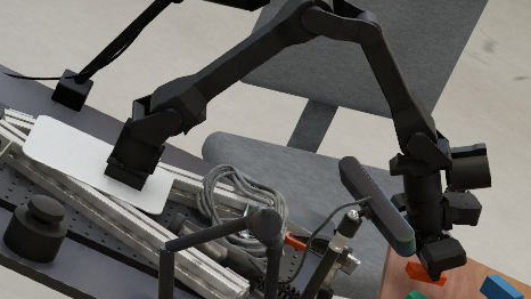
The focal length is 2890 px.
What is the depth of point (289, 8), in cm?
418.3
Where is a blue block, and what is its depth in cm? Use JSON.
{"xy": [501, 298], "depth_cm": 440.8}
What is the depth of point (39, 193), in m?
4.234
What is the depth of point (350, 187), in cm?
402.6
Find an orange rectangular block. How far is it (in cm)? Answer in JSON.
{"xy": [413, 272], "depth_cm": 439.8}
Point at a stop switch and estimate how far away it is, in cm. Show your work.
Position in the image: (41, 224)
Edge pixels: (23, 257), (51, 198)
Size in pixels = sqrt((51 - 23)^2 + (257 - 198)^2) = 65 px
Actual size: about 9.3 cm
Distance = focal length * actual size / size in pixels = 2890 * 9.3 / 65 = 413.5 cm
